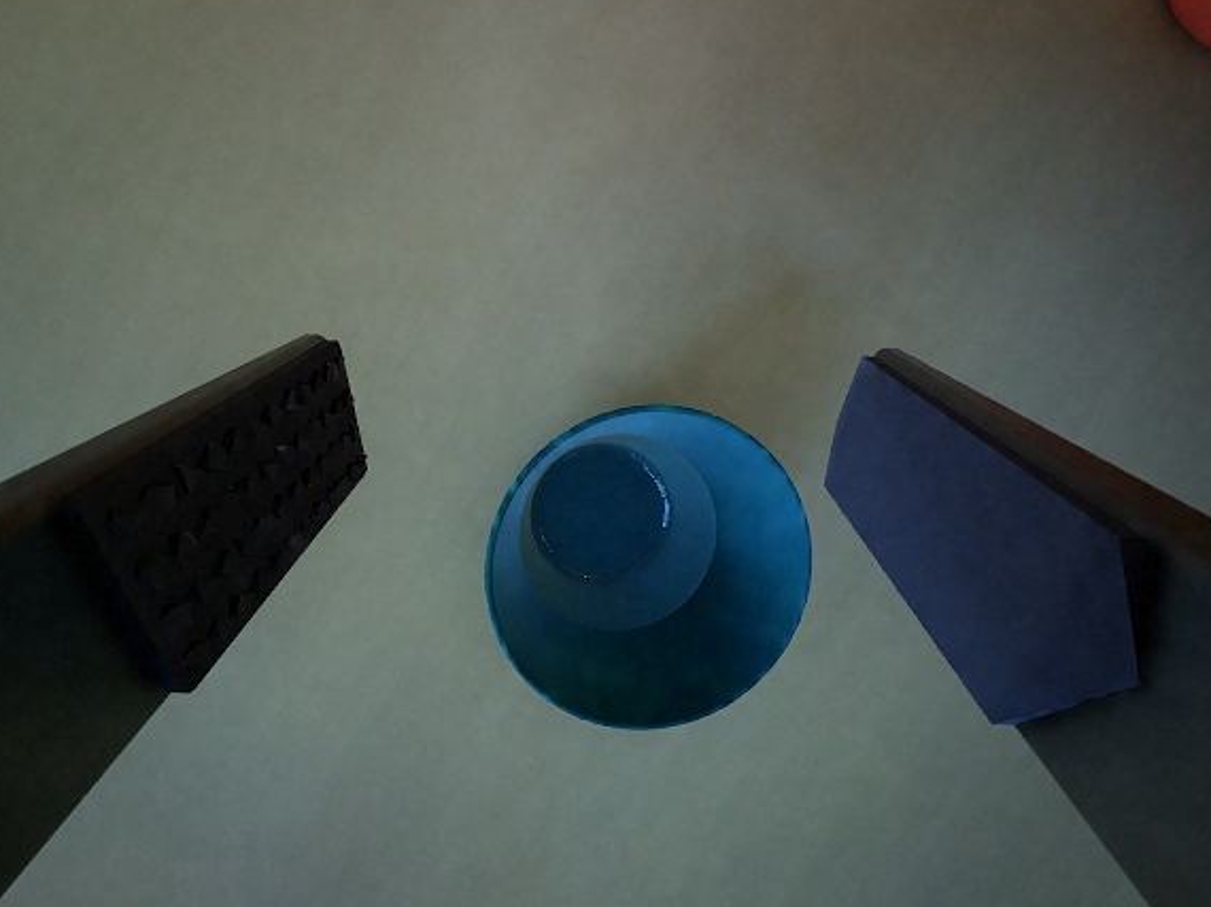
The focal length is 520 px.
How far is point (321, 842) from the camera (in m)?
0.200
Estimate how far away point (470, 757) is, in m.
0.203
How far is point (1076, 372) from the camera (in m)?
0.213
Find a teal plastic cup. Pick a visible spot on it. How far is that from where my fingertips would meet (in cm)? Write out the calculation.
Where the fingertips would meet: at (595, 414), depth ≈ 9.0 cm
Teal plastic cup: at (689, 512), depth ≈ 15.9 cm
Ahead = object depth − fingertip depth = 15.9 − 9.0 = 6.9 cm
Right of the fingertips ≈ 3.1 cm
Down from the fingertips ≈ 2.1 cm
Distance = √(ahead² + right² + down²) = √(6.9² + 3.1² + 2.1²) = 7.9 cm
